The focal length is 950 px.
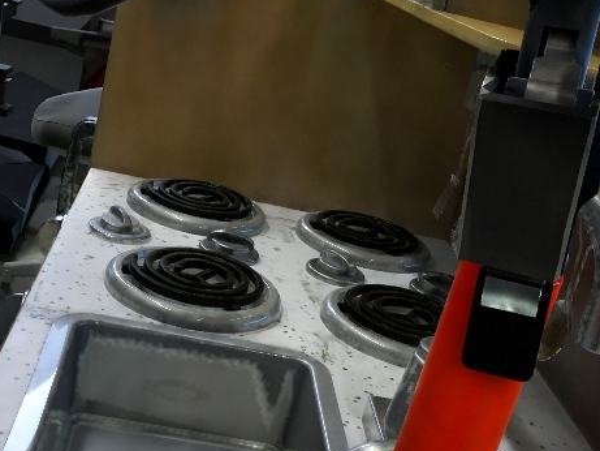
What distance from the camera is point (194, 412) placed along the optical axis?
650 millimetres

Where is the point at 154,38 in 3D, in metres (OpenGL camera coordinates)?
(-0.143, 0.184, -0.934)

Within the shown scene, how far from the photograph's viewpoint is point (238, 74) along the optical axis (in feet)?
3.121

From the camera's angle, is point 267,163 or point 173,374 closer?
point 173,374

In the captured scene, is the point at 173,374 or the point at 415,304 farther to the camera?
the point at 415,304

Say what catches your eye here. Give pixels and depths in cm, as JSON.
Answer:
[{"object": "stove knob", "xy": [124, 226], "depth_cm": 78.3}, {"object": "hob knob", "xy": [329, 265], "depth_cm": 81.8}, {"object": "faucet", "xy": [594, 215], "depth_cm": 44.9}]

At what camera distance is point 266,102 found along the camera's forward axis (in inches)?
37.88

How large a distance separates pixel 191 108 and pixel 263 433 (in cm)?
40.6

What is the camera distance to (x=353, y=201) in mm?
1002

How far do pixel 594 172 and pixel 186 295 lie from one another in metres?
0.414

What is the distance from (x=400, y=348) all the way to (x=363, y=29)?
0.388 metres

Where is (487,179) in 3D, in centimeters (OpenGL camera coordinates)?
(5.3, 1.3, -26.9)

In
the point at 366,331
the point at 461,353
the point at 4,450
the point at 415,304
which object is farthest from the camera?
the point at 415,304

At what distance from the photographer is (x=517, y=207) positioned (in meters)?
0.271

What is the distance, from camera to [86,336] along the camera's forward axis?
628mm

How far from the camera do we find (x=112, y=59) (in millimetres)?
937

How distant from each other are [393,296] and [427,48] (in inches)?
12.19

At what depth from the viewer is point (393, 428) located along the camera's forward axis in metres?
0.532
